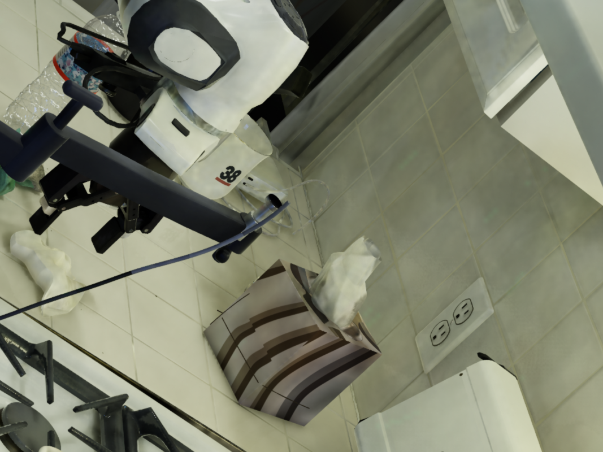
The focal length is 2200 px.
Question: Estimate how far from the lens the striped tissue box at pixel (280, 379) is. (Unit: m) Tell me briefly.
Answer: Approximately 2.38 m.

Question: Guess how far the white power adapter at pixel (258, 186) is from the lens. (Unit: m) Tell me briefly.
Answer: It's roughly 2.81 m from the lens.

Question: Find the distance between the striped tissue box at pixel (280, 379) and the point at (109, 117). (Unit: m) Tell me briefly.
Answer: I'd say 0.48 m.

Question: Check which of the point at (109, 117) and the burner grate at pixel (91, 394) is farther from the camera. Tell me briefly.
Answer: the point at (109, 117)

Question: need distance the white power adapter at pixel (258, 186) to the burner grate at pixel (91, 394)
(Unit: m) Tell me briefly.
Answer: Roughly 0.69 m.

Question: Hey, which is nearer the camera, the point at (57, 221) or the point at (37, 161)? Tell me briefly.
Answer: Going with the point at (37, 161).

